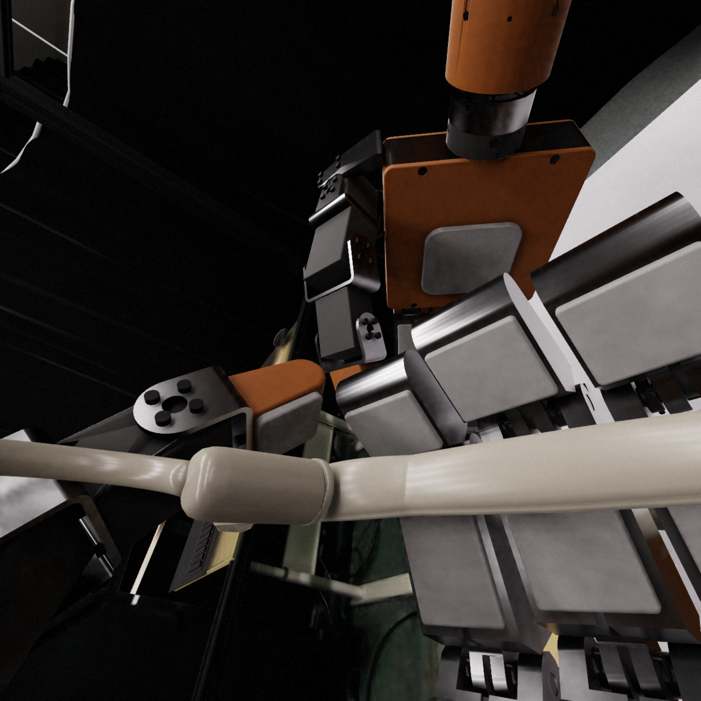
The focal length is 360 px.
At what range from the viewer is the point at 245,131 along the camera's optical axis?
1.392m

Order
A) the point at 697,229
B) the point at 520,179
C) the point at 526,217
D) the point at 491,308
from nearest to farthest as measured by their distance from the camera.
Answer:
the point at 697,229, the point at 491,308, the point at 520,179, the point at 526,217

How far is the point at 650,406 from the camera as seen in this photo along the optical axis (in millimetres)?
86

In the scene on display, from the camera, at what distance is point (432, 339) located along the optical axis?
0.331 ft

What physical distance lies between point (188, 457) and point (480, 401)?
0.080 m

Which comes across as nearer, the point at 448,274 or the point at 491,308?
the point at 491,308

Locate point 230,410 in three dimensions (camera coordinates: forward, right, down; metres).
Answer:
(0.100, -0.033, 0.017)

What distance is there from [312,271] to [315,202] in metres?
1.451

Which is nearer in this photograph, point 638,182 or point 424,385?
point 424,385

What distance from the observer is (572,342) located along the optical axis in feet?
0.267

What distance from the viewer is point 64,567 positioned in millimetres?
87

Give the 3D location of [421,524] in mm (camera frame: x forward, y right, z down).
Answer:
(116, 23, 56)

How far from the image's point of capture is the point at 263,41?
1271 mm

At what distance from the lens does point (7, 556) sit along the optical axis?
0.069m

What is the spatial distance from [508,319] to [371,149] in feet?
0.592

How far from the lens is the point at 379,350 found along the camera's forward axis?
0.207 metres

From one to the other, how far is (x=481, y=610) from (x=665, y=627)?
0.134 feet
